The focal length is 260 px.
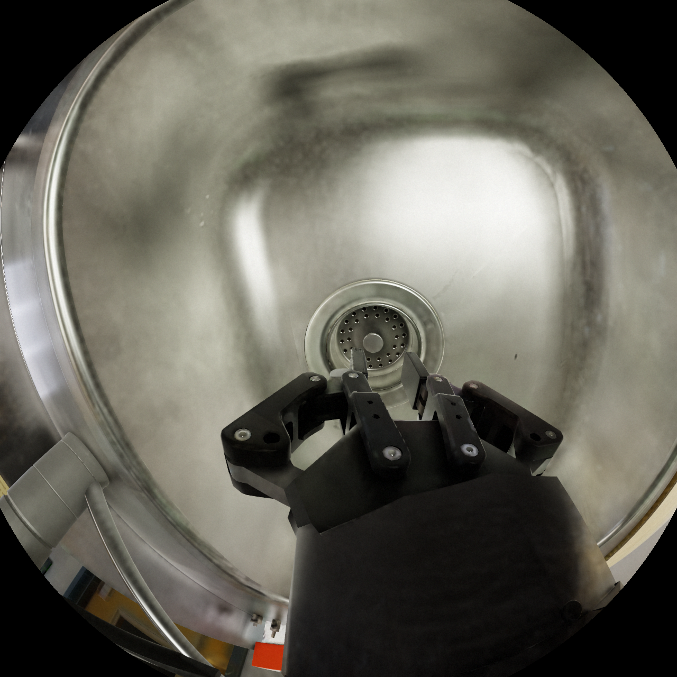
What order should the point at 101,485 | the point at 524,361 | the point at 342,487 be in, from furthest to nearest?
the point at 524,361, the point at 101,485, the point at 342,487

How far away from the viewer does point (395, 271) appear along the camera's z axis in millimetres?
190

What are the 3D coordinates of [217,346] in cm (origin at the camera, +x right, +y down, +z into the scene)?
(-8.7, 0.6, 17.5)

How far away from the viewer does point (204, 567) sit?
0.449ft

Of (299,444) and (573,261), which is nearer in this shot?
(299,444)

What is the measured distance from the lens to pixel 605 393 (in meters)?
0.15

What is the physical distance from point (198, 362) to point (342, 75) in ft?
0.67

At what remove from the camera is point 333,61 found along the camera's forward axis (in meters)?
0.09

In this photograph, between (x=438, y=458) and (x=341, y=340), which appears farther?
(x=341, y=340)

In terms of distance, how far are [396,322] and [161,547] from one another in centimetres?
30.9

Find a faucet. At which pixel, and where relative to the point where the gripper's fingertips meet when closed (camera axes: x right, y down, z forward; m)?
(95, 504), offset (-0.170, 0.080, -0.088)

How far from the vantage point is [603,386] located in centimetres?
15.6

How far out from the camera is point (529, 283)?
0.18 meters

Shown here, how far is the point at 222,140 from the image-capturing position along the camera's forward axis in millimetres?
129

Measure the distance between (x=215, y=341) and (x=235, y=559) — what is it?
167 mm

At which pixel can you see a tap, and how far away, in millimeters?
(77, 467), 84 millimeters

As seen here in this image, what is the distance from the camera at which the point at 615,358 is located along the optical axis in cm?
13.9

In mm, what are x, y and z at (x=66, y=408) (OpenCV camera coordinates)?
(-158, 41, 88)

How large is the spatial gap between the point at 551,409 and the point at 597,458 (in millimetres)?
82
